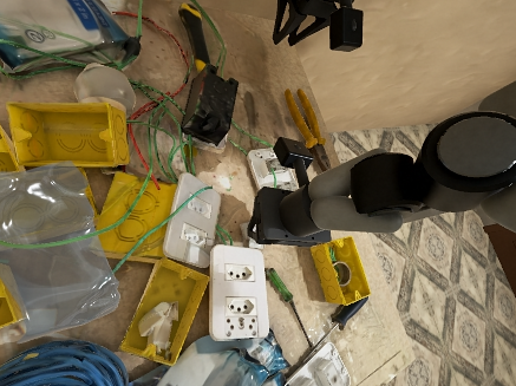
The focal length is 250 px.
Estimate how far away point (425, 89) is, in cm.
151.9
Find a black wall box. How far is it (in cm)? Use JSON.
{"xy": [214, 91], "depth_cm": 39.1}
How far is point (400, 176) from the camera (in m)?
0.221
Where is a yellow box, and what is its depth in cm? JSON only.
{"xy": [53, 139], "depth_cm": 31.9}
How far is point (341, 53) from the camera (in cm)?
95.2
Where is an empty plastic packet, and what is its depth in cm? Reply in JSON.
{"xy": [50, 298], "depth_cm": 24.9}
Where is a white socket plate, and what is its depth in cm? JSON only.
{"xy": [319, 374], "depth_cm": 40.1}
